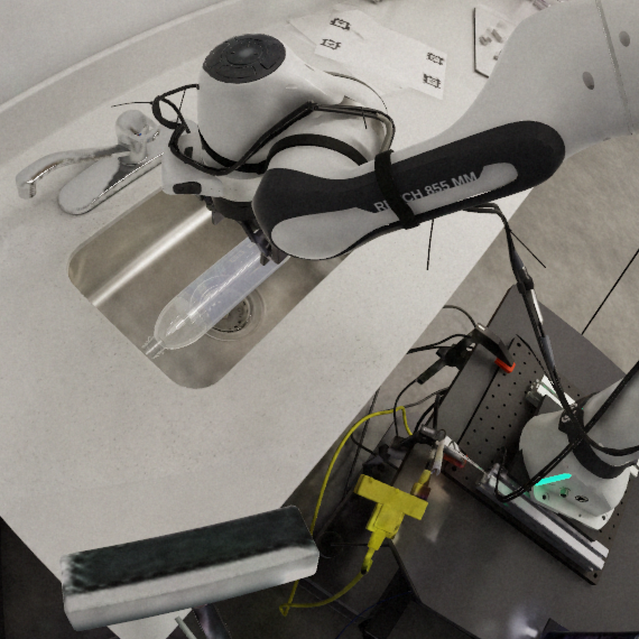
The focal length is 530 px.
Input: depth of the white paper sheet seen at (337, 40) relative to the spot at (629, 434), how much more
Output: Approximately 425 mm.
Input: Find which of the spot at (582, 33) and the clear water bottle seen at (197, 302) lies farther from the camera.
Output: The clear water bottle seen at (197, 302).
Input: what is distance between the chrome faucet seen at (132, 153) and the clear water bottle seen at (197, 302)
Output: Approximately 234 mm.
Input: Which of the spot at (519, 144) and the chrome faucet seen at (132, 153) is at the front, depth-wise?
Output: The spot at (519, 144).
Input: how far away is the spot at (629, 434) from the spot at (582, 33)
Output: Approximately 505 mm.
Input: Quick one: depth of the spot at (5, 593)?
Output: Approximately 1080 mm.
Input: what depth is the spot at (443, 141) at
Output: Approximately 344 mm.
